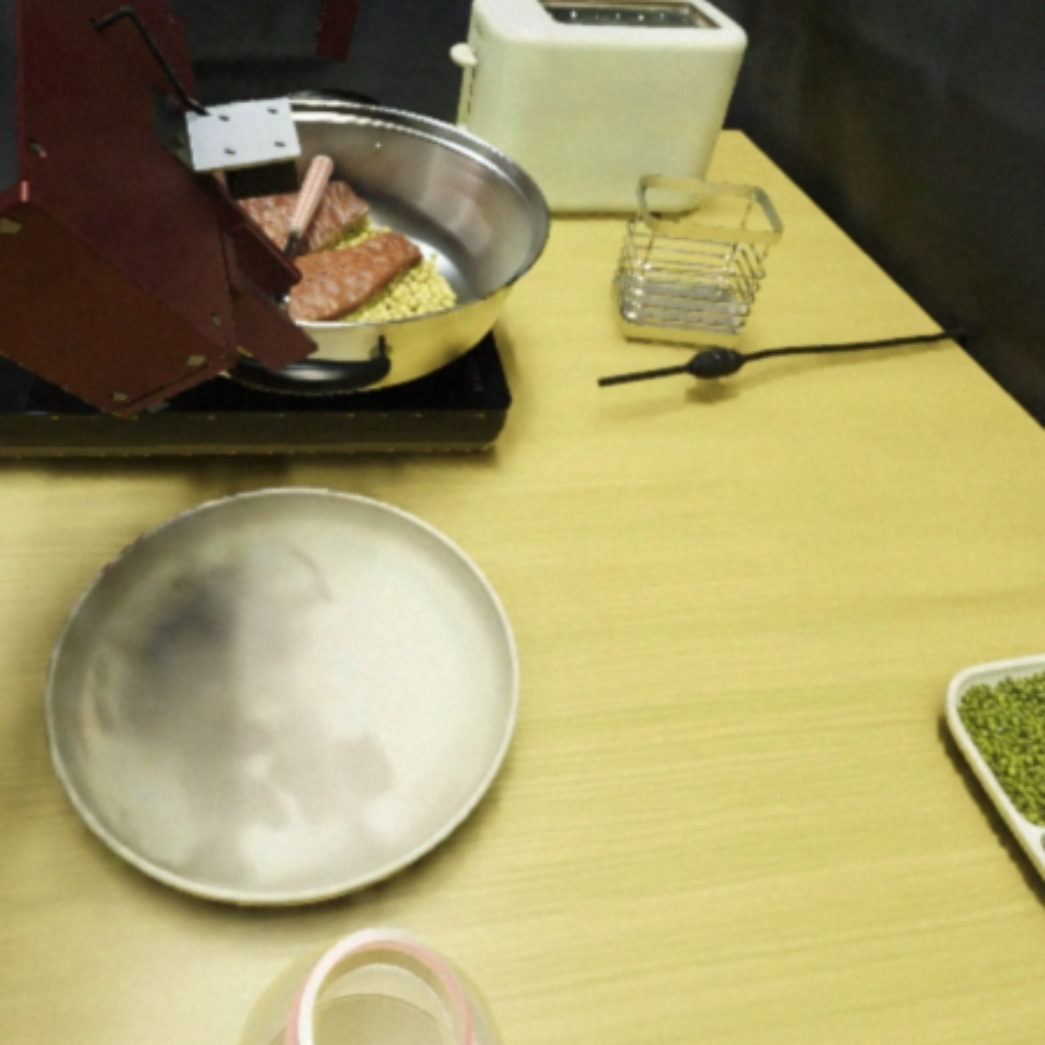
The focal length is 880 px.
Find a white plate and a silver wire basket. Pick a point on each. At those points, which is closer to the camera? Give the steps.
White plate: pixel (322, 631), depth ≈ 44.6 cm
Silver wire basket: pixel (711, 306), depth ≈ 70.5 cm
Compare the depths: 44.6 < 70.5
Closer: white plate
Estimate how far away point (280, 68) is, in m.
1.226
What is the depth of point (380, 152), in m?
0.636
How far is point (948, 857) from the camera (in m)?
0.392
